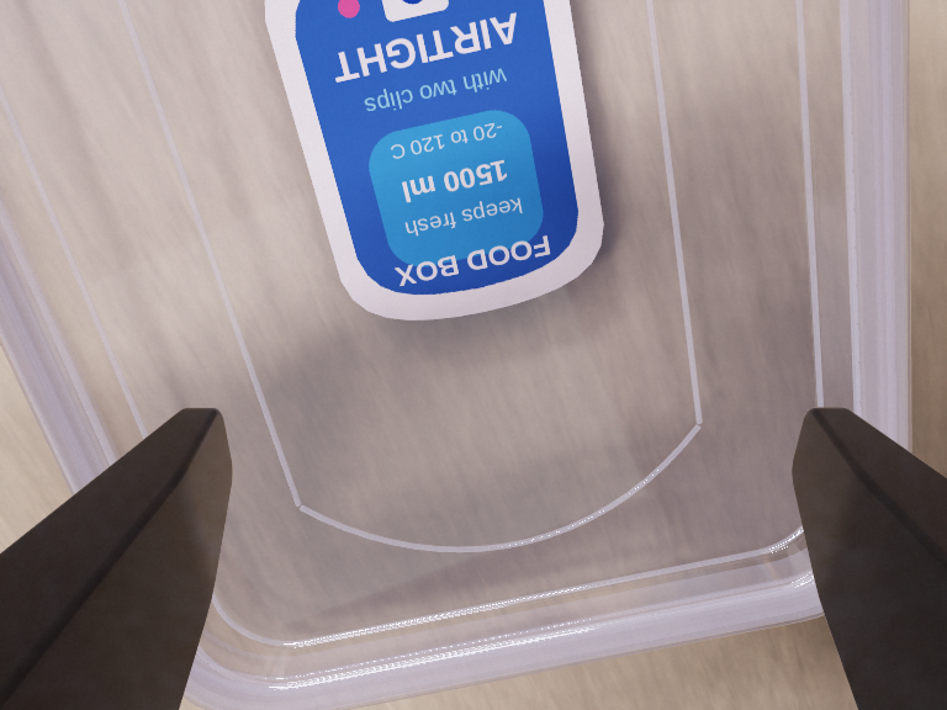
How far would the fingers have to move in a straight line to touch the point at (x=490, y=58)?
5.6 cm in a straight line.
Tell me whether the point at (x=327, y=157) is left or right of the end effector.
Left, that's it.
Sideways adjustment for the point at (x=343, y=217)?
Should be 2.4 cm to the left.
